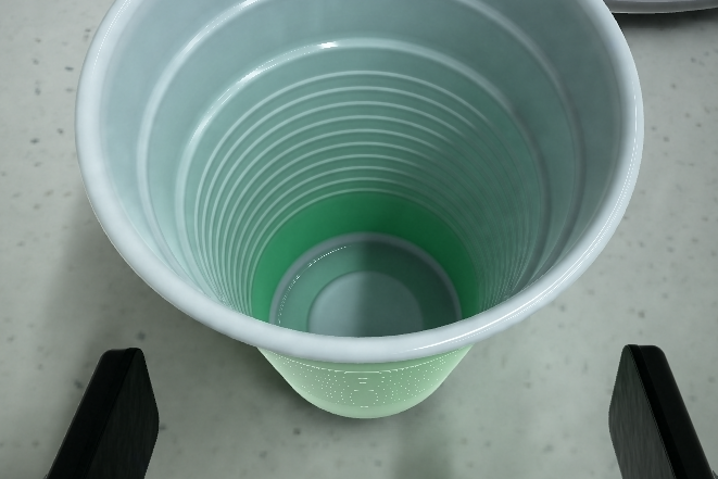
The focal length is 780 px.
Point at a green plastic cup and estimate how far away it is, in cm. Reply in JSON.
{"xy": [340, 73], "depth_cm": 17.8}
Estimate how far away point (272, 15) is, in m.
0.16
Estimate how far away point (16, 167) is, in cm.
25.1
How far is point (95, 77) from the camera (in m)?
0.12
